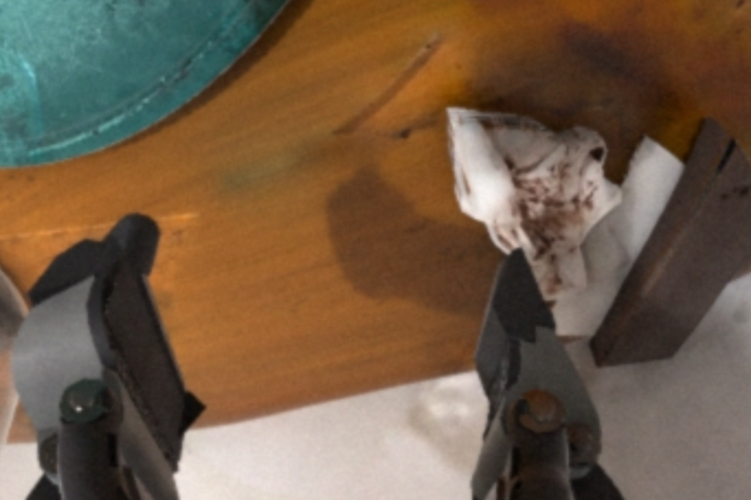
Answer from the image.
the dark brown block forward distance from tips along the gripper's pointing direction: 1.6 in
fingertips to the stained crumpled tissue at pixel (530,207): 3.8 in
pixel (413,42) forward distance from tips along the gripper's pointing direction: 2.7 in
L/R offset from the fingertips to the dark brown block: 6.1 in right
